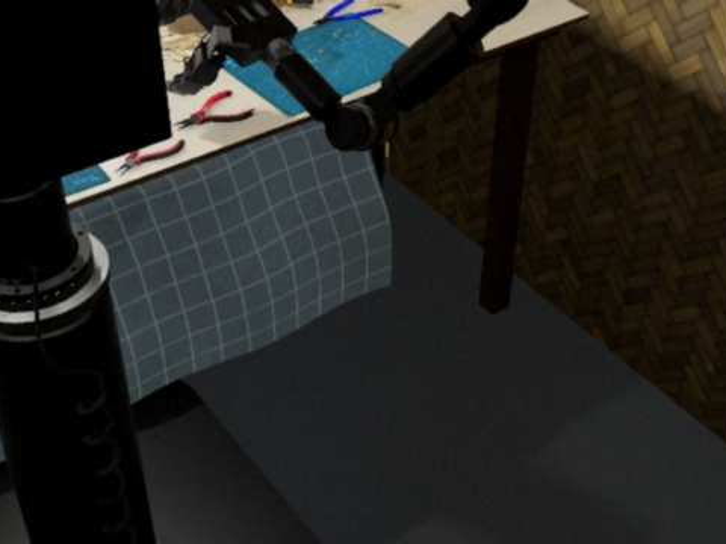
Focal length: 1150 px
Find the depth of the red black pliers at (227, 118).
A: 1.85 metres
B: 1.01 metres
A
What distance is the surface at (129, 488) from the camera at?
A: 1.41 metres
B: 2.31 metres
A
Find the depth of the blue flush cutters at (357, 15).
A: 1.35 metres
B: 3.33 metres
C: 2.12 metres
C
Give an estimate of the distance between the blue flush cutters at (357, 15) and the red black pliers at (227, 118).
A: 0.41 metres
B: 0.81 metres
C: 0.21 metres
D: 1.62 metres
A
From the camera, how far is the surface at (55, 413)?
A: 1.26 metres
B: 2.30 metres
A
